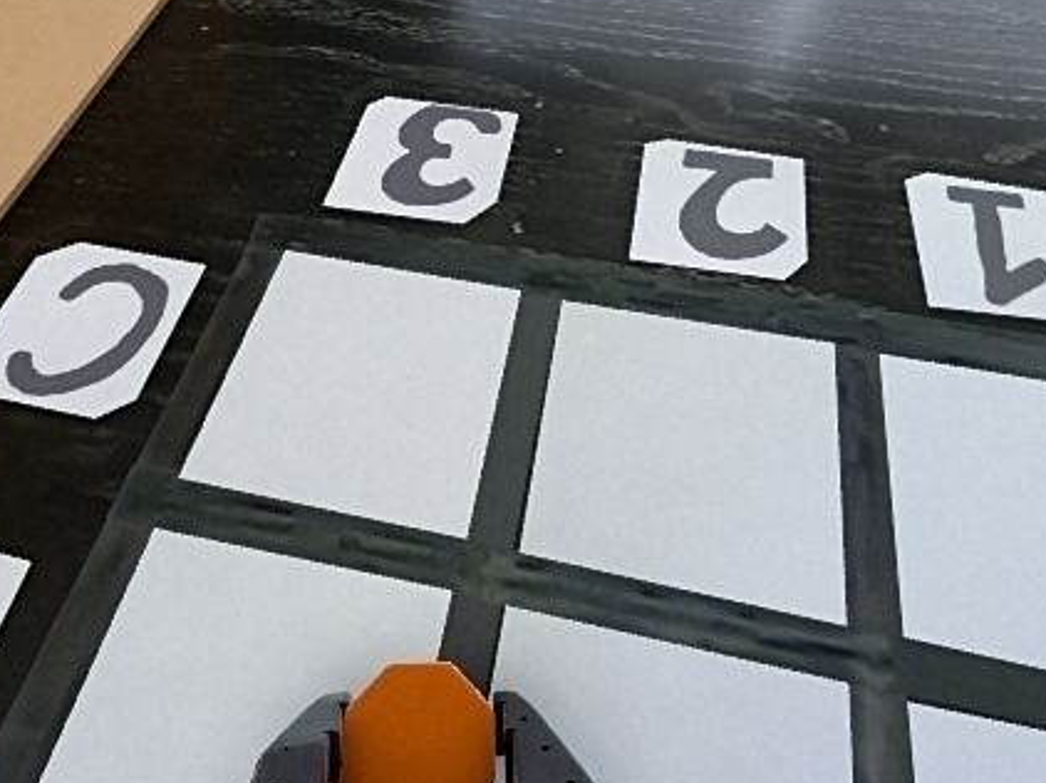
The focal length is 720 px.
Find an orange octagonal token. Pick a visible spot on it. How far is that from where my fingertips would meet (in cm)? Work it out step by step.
Where the fingertips would meet: pixel (429, 704), depth ~ 15.4 cm
Orange octagonal token: pixel (437, 764), depth ~ 13.5 cm
Ahead = object depth - fingertip depth = 13.5 - 15.4 = -1.9 cm
Right of the fingertips ~ 0.3 cm
Down from the fingertips ~ 0.1 cm
Distance = sqrt(ahead**2 + right**2 + down**2) = sqrt((-1.9)**2 + 0.3**2 + 0.1**2) = 1.9 cm
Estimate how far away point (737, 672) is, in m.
0.18
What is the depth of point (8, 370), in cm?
22.8
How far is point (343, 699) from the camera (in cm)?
14.5
